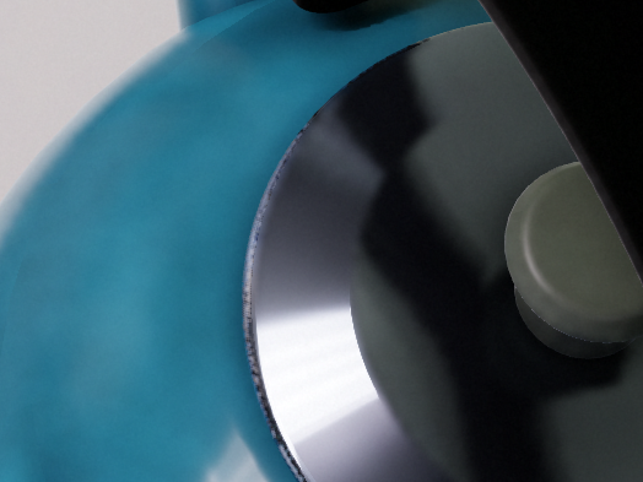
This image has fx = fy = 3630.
The point at x=150, y=241 is how far from the camera?
21.6 inches
Give the depth of the point at x=54, y=245 relative to the camera.
22.1 inches
Along the viewing direction, how far away is the point at x=357, y=45?
22.3 inches
Q: distance between the point at x=150, y=241 and the point at x=357, y=45?
1.9 inches
What's the distance from my viewpoint to the point at x=279, y=229?
21.0 inches
Give me the range from the camera to the point at x=21, y=204.
22.8 inches
how about the point at x=79, y=411, is it farther than 30 inches from the camera
no
Where along the depth axis is the point at x=554, y=155, counting from the camera?
21.3 inches
